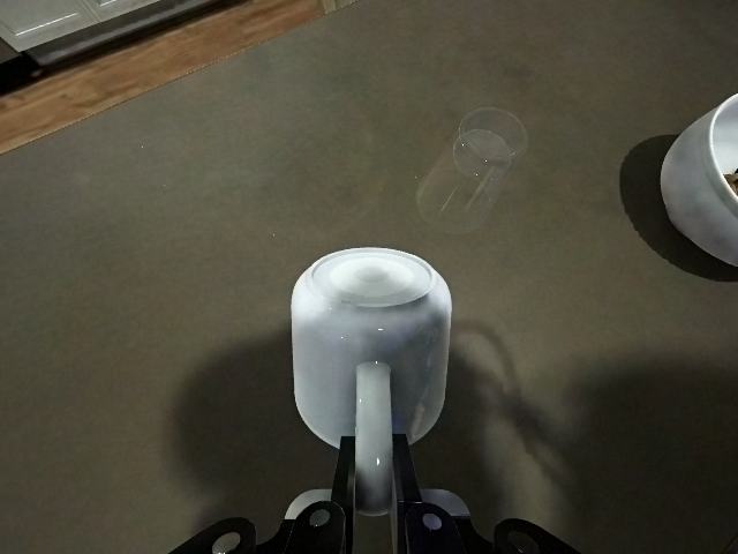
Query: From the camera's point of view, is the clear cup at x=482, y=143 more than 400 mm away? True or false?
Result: false
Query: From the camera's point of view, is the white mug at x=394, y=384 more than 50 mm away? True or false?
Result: true
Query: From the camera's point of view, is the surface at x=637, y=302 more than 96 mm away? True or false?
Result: true
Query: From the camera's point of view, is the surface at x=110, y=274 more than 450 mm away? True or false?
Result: false
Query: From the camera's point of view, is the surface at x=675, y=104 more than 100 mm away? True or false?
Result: true
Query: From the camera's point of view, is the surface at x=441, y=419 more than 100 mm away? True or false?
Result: true
